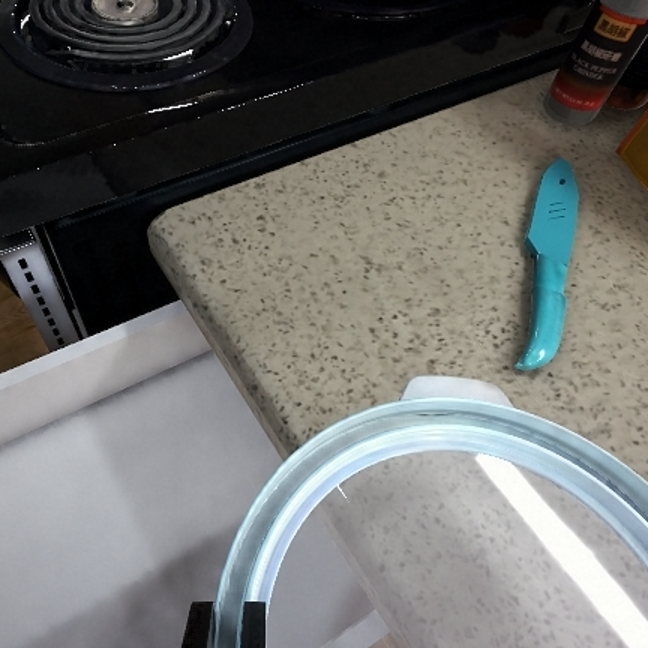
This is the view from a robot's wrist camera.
Operator: How far off is the teal knife at (x=545, y=299) from whoever took this picture (millimetres)?
Robot: ~325 millimeters.
Operator: need to line up on the teal knife at (x=545, y=299), how much each way
Answer in millimetres.
Robot: 182 millimeters right, then 118 millimeters up.
